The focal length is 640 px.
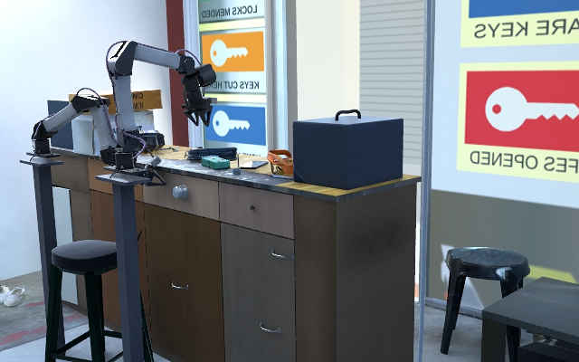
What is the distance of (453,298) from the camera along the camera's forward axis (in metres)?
2.85

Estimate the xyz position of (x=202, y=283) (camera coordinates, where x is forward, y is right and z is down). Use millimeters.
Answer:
(2584, -355, 418)

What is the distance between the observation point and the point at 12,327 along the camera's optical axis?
3.28 meters

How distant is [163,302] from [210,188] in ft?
2.21

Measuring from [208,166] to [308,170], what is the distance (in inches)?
22.17

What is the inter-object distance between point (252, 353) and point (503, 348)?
0.92m

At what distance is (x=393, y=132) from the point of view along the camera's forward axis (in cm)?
220.5

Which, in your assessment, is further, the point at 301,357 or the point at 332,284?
the point at 301,357

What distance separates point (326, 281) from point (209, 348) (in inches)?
30.70

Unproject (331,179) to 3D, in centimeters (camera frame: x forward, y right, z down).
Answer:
(210.3, 13.9, -0.4)

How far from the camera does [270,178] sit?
232.5 centimetres

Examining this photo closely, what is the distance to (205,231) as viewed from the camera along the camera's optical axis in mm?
2517

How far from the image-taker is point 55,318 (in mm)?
2649

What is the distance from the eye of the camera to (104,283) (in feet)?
10.45

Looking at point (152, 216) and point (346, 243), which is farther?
point (152, 216)

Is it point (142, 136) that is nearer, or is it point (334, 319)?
point (334, 319)

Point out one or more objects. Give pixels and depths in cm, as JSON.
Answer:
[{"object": "drawer", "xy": [270, 205], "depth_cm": 222.2}, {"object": "cabinet door", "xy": [251, 256], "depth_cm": 233.9}, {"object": "dark case", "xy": [378, 153], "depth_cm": 215.6}, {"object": "black plastic stool", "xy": [510, 281], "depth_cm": 272.5}]

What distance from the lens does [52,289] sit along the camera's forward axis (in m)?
2.64
